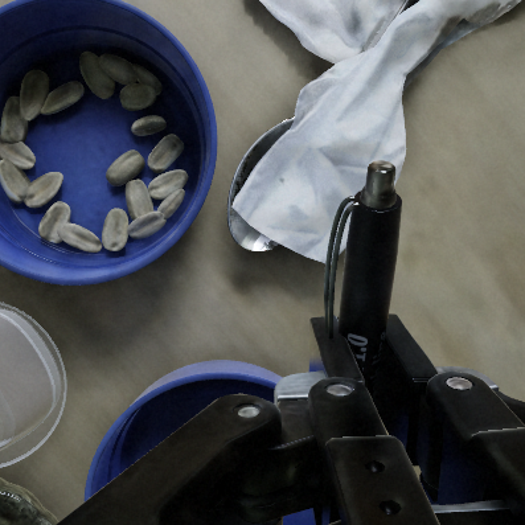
1. Tell me the horizontal and vertical moves to align the end effector with the seed at pixel 72,91. Report lengths in inches. Round it.
left by 4 inches; up by 2 inches
2. Along the approach axis only, how far from the fingertips to the seed at pixel 72,91? Report lengths in inches. Round it.
5 inches
